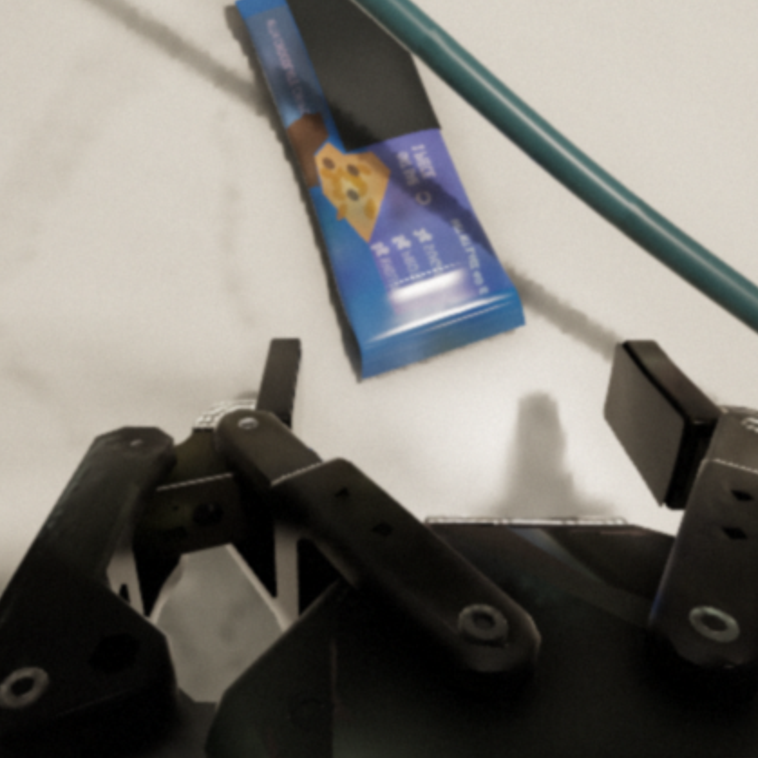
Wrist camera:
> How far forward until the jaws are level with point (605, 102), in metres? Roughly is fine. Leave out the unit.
0.09
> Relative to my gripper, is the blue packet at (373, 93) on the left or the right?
left
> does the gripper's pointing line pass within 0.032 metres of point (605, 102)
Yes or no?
no
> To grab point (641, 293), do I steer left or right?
right
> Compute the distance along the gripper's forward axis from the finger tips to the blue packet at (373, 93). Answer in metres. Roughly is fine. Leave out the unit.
0.07
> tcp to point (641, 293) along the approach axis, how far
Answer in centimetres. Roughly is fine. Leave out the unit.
4
